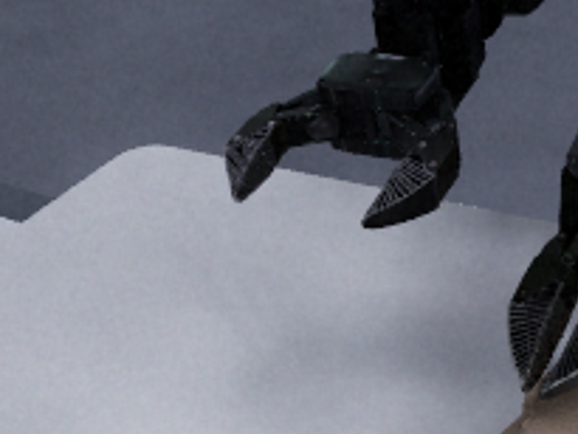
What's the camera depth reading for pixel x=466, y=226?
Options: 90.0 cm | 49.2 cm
90.0 cm
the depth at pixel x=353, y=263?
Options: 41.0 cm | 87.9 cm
87.9 cm
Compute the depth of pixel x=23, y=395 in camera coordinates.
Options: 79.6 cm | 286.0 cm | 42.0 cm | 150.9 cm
79.6 cm
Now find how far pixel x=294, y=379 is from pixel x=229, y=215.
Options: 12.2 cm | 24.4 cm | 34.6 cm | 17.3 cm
24.4 cm
